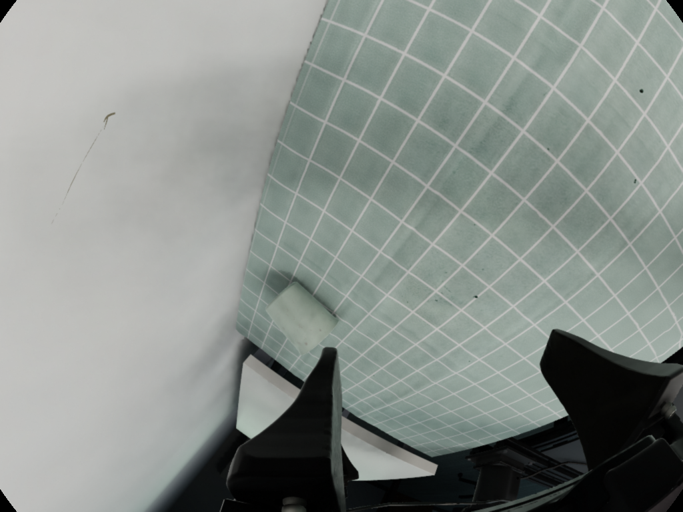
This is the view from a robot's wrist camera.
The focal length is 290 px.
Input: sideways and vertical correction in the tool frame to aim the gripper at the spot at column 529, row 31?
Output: It's 0.092 m right and 0.200 m up.
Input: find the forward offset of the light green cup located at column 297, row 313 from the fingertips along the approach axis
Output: Something like 0.221 m.
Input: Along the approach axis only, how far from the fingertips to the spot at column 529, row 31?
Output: That'd be 0.086 m.
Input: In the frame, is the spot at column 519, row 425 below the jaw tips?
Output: Yes.
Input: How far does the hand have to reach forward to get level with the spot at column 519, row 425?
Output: Something like 0.177 m.
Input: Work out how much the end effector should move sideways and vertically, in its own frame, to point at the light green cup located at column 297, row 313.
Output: It's 0.116 m left and 0.102 m down.
